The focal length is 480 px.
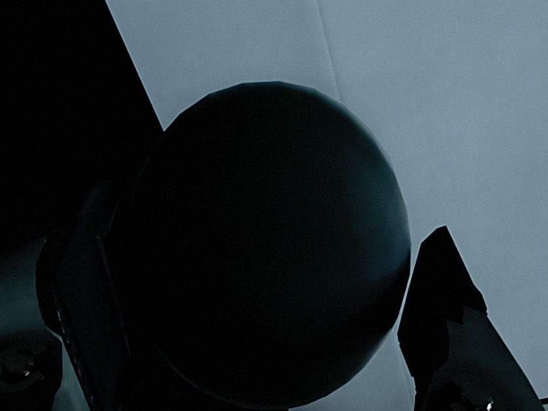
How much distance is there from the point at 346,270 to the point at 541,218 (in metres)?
0.108

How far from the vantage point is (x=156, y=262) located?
4.05 inches

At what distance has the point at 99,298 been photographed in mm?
104

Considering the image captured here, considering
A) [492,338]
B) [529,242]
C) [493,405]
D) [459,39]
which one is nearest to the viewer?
[493,405]

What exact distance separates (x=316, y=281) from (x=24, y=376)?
0.184 ft

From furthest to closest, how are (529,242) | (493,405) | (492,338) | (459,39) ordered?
(529,242) > (459,39) > (492,338) > (493,405)

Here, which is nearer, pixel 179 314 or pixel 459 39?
pixel 179 314

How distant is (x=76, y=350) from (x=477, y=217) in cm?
13.8

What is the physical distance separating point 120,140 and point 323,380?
0.323 feet

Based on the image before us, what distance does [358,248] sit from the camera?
10.1cm

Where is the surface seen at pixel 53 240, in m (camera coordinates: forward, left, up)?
(0.086, 0.040, -0.006)

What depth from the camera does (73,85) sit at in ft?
0.484

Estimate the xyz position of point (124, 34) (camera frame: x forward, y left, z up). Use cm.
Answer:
(13.9, 4.4, 5.1)

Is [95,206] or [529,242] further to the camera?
[529,242]

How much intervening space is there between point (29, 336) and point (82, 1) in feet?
0.324

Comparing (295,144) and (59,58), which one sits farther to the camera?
(59,58)

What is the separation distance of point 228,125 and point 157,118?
0.225 feet

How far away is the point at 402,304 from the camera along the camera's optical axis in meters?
0.194

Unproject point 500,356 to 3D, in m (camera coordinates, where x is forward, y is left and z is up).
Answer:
(0.094, -0.043, -0.029)

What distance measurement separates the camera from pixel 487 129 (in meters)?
0.155

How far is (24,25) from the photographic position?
13.8 cm

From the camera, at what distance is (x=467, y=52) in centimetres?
14.1

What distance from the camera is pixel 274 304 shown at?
10.2cm
